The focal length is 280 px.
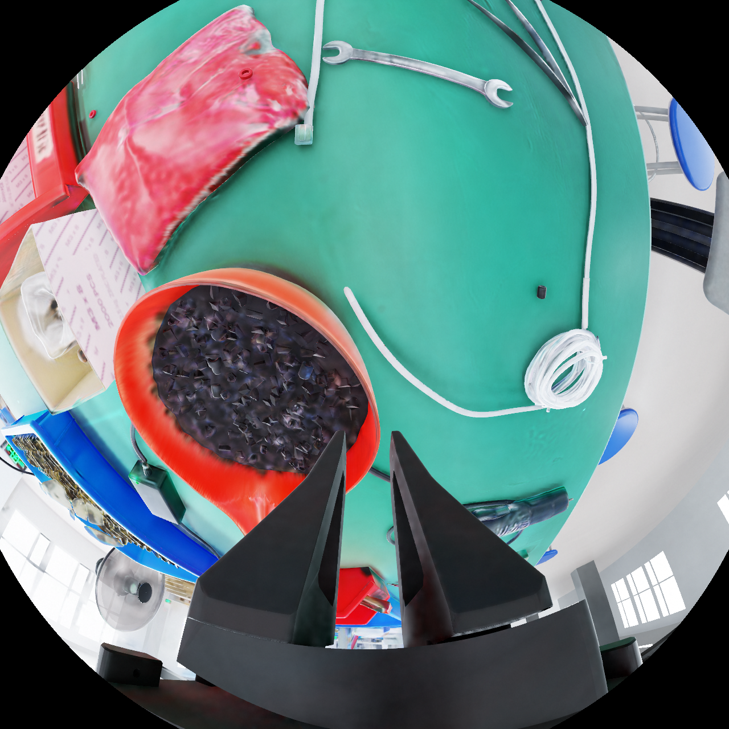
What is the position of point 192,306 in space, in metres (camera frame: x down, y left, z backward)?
(-0.031, 0.092, -0.130)

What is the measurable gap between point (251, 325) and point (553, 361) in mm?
222

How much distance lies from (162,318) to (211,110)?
126mm

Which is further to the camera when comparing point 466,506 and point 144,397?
point 466,506

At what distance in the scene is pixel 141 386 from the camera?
14.4 cm

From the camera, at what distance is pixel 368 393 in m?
0.119

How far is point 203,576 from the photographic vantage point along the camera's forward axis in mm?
33

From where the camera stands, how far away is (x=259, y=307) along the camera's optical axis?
0.133m

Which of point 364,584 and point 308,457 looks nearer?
point 308,457

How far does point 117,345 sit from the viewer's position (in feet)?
0.350

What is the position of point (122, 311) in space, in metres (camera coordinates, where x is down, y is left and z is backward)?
(-0.039, 0.178, -0.151)

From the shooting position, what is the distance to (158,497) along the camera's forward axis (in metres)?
0.291

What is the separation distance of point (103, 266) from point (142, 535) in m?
0.459

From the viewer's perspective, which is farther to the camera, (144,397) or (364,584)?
(364,584)

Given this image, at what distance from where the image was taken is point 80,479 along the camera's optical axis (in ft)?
0.782

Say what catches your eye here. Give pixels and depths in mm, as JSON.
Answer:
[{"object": "white coiled cable", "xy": [543, 359], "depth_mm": 196}, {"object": "black electric screwdriver", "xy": [552, 507], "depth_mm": 307}, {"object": "power adapter", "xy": [164, 493], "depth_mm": 294}]

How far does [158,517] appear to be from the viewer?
385 millimetres

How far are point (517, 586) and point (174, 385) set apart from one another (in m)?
0.197
